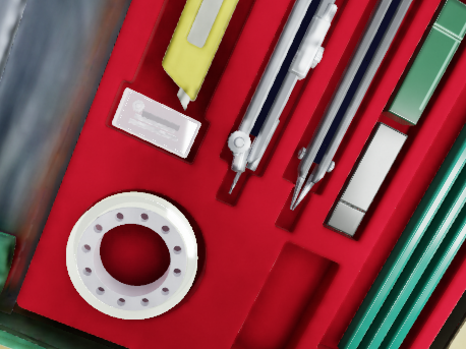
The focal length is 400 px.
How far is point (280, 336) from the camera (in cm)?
15.9
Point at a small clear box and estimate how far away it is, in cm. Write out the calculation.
Position in the image: (171, 130)
Edge pixels: (118, 105), (194, 140)
Span in the image = sqrt((194 - 118)^2 + (140 - 105)^2) = 84 px
Actual span: about 2.6 cm
Distance = focal length * actual span / span in the image = 400 * 2.6 / 84 = 12.4 cm
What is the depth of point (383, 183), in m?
0.14
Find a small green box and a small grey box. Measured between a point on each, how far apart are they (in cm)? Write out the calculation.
Small green box: pixel (446, 37), depth: about 12.8 cm
Small grey box: pixel (352, 197), depth: about 13.8 cm
Difference in the image plane: about 5.7 cm
Depth difference = 13.8 - 12.8 = 1.0 cm
Distance = sqrt(difference in the image plane^2 + depth difference^2) = sqrt(5.7^2 + 1.0^2) = 5.8 cm
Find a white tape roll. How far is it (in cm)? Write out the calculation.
Position in the image: (184, 254)
Edge pixels: (66, 255), (197, 255)
Span in the image = 197 - 66 = 131 px
Actual span: about 4.4 cm
Distance = focal length * actual span / span in the image = 400 * 4.4 / 131 = 13.4 cm
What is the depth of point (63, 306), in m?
0.14
